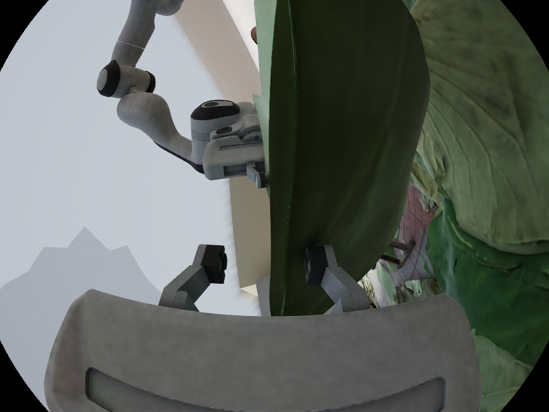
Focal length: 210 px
The estimated depth of the green leaf located at (432, 154) from the camera is 30.1cm.
Looking through the camera, the surface at (194, 342) is about 6.3cm away.
The z-distance from the camera to the surface at (321, 104) is 7.6cm.
Measured from the camera, the closer of the surface at (335, 101) and the surface at (342, 175) is the surface at (335, 101).
The distance from the camera to the surface at (331, 85) comes out to 7.2cm.
